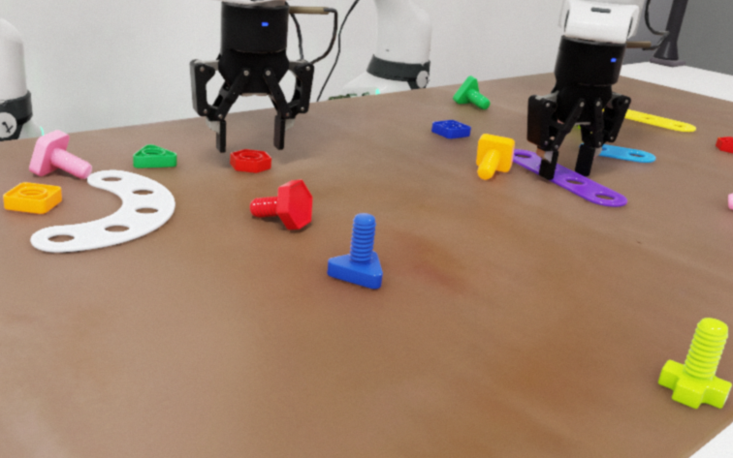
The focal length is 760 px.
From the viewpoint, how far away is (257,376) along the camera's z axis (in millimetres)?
513

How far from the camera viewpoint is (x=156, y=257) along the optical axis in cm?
66.2

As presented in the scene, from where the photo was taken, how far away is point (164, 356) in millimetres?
522

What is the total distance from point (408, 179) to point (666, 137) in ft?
1.74

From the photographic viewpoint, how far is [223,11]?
0.82 m

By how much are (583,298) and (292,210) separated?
27.9 cm

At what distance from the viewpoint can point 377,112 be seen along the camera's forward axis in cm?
120.4

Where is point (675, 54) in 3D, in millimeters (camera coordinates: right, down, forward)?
(739, -418, 1879)

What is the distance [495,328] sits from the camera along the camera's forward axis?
60.8 centimetres

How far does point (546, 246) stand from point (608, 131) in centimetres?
28.6

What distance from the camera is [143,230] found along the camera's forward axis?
27.43 inches

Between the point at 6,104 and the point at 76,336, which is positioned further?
the point at 6,104

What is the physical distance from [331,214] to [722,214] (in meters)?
0.47

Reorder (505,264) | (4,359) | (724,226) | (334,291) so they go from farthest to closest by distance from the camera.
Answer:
(724,226) → (505,264) → (334,291) → (4,359)

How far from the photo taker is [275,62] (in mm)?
859

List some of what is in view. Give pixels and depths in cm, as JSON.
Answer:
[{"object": "red screw", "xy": [299, 201], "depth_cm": 74.4}, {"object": "red hexagonal nut", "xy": [246, 157], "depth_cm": 91.3}, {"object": "light green screw", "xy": [697, 375], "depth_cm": 53.8}, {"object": "blue screw", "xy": [356, 269], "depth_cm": 64.7}, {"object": "white curved plate", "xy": [161, 202], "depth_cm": 76.6}, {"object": "pink screw", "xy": [54, 155], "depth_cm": 80.7}]

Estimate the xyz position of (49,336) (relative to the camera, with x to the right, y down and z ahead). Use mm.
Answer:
(-227, 77, 530)

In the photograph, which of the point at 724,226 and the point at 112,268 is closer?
the point at 112,268
